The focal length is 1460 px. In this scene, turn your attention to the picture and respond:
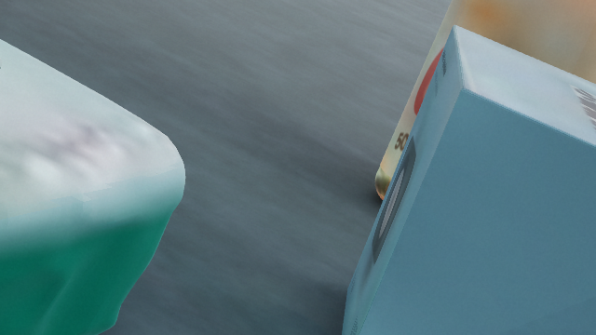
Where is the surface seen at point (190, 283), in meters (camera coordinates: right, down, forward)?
(-0.028, 0.031, 0.384)

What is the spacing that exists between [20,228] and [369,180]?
0.891ft

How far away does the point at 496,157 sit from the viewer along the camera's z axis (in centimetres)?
33.3

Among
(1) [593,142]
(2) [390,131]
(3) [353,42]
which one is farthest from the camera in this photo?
(3) [353,42]

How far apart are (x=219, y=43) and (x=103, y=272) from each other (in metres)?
0.323

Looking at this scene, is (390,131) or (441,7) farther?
(441,7)

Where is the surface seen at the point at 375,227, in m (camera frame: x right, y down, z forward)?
(0.022, 0.017, 0.405)

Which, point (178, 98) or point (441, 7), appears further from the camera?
point (441, 7)

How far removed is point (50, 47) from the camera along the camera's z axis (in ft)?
1.725

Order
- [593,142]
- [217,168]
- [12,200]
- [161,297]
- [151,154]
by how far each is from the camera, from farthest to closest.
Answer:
[217,168] > [161,297] > [593,142] > [151,154] > [12,200]

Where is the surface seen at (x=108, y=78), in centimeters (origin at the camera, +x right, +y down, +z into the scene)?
(-6.7, -3.2, 51.9)

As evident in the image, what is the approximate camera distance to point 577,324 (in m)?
0.341

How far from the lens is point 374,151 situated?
56.5 cm

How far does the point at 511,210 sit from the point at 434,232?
0.73 inches

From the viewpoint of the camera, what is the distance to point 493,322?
343mm

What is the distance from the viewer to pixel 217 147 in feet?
1.625

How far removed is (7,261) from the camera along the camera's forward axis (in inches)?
10.66

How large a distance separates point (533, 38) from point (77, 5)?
0.206 m

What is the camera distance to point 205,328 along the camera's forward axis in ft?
1.190

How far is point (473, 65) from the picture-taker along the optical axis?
35.7 centimetres

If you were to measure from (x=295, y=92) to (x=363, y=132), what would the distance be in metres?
0.036

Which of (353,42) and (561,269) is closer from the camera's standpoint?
(561,269)
